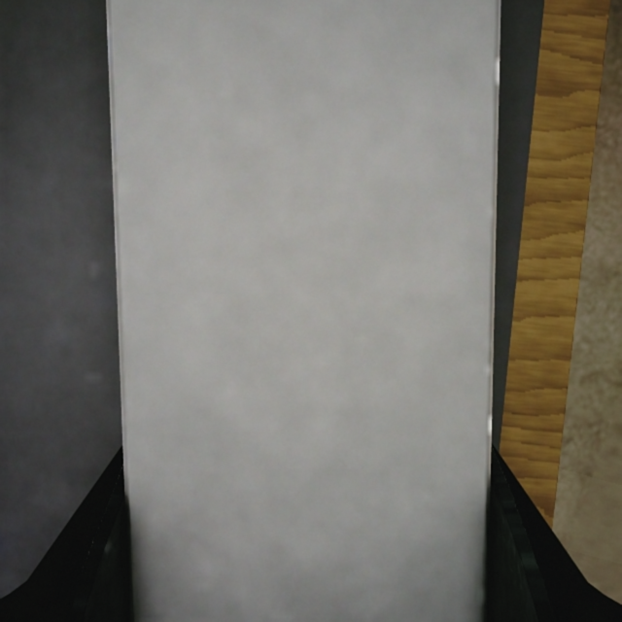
(1) I need to know which of the spot at pixel (56,72) and the spot at pixel (339,231) is farther from the camera.
Solution: The spot at pixel (56,72).
(2) Work out how far the spot at pixel (380,64) is from the camera's viewpoint. Answer in meters. Roughly is fine.
Solution: Approx. 0.07 m.
(3) Is the spot at pixel (591,198) at less than 0.9 m from the camera?
Solution: Yes.
(4) Estimate how far the spot at pixel (143,345) lies from the spot at pixel (56,72) in the physical scene. Answer in meters. Roughly is fine.
Solution: Approx. 0.07 m.
